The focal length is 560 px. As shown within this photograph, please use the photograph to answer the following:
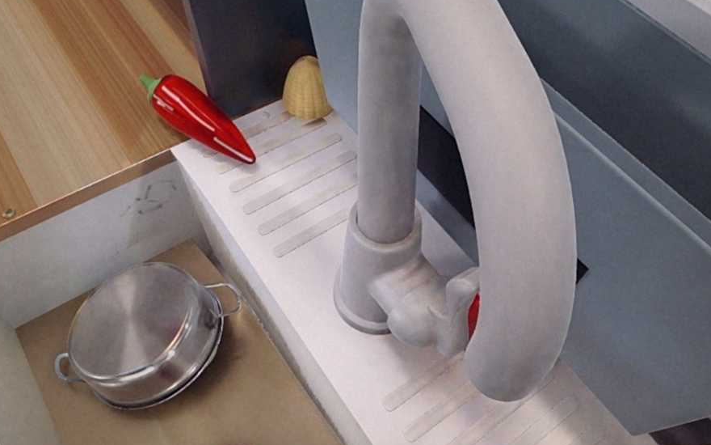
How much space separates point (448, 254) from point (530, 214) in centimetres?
24.4

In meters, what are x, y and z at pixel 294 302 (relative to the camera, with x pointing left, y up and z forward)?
(0.034, -0.044, 0.312)

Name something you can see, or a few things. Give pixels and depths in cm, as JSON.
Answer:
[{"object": "tap lever", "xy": [437, 313], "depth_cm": 23.9}, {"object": "tap spout", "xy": [506, 144], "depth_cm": 9.0}, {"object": "silver metal pot", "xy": [157, 353], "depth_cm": 34.2}, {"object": "red chili pepper", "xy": [187, 113], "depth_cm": 35.7}]

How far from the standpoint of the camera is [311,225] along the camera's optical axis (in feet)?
1.12

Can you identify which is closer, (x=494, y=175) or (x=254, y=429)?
(x=494, y=175)

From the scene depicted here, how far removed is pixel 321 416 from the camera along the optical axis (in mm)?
371

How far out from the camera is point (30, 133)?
1.240 feet

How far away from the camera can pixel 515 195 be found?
0.09 metres

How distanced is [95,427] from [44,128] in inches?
7.86

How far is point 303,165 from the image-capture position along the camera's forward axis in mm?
367

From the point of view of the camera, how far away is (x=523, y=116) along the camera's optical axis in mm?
91

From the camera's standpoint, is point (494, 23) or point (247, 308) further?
point (247, 308)

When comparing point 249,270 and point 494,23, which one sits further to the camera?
point 249,270

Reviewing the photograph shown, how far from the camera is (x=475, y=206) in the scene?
0.10 meters

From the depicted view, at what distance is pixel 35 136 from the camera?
1.235ft

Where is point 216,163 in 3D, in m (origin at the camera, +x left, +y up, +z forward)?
(0.089, 0.038, 0.366)

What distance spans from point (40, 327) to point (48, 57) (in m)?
0.20

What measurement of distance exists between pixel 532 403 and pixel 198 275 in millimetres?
266
